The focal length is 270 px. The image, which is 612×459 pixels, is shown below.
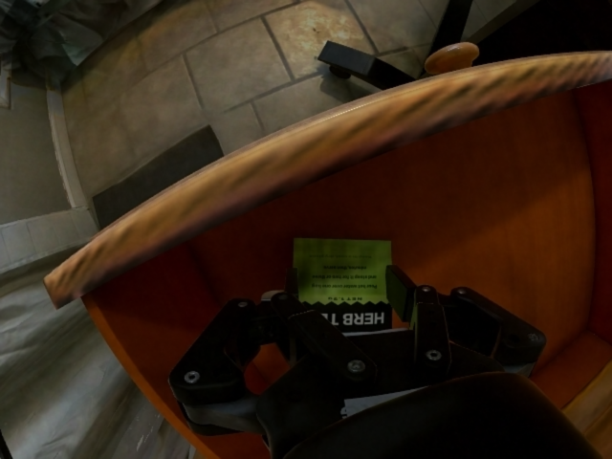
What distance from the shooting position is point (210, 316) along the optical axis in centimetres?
20.7

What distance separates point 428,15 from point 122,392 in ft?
5.276

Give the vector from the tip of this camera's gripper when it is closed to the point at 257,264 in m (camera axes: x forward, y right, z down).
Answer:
(0.050, -0.064, -0.002)

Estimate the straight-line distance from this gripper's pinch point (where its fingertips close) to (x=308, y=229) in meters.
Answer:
0.058

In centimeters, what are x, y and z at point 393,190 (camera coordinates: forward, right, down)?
(20.9, 7.2, -3.2)

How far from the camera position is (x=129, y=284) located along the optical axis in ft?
0.425

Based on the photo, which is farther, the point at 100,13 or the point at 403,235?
the point at 100,13

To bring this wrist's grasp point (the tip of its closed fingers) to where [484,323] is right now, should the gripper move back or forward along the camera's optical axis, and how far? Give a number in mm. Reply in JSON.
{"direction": "back", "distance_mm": 75}

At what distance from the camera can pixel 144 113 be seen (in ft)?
2.566

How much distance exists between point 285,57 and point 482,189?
0.799 metres

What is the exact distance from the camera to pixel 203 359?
7.5cm

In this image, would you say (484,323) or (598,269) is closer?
(484,323)

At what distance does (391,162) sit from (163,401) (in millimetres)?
231

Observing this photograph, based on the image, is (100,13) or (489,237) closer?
(489,237)

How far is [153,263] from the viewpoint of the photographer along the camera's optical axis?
161 millimetres

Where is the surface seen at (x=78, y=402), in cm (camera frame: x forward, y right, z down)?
(36.5, -53.6, 40.7)

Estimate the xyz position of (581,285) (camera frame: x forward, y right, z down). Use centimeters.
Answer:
(23.2, 40.6, 8.2)

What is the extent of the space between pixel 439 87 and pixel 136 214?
0.370 feet

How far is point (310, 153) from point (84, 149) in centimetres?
121.1

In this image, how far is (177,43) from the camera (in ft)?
2.399

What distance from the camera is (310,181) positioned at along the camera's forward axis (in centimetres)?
7.9

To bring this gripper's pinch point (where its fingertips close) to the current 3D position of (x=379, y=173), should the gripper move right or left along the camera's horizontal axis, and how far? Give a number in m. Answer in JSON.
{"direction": "right", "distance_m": 0.036}

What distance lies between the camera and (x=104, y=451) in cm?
35.2

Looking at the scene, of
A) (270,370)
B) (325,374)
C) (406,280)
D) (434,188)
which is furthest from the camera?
(270,370)

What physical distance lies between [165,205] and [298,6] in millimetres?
1010

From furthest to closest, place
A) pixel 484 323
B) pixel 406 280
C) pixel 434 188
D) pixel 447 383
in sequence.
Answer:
pixel 434 188 > pixel 406 280 > pixel 484 323 > pixel 447 383

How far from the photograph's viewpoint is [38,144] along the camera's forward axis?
61.5 cm
